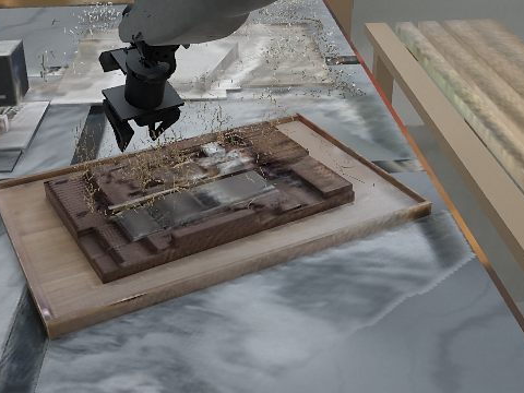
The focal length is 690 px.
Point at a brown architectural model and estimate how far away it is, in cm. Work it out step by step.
Pixel: (188, 195)
Edge pixels: (65, 226), (304, 147)
Span in pixels = √((304 − 65)² + (226 − 147)²) = 252 px
Real span ≈ 43.9 cm
Distance = focal length × real span ÷ span in pixels = 690 × 43.9 ÷ 252 = 120.2 cm
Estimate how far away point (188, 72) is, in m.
1.653
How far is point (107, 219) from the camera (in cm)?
105.7
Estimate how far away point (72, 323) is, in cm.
88.7
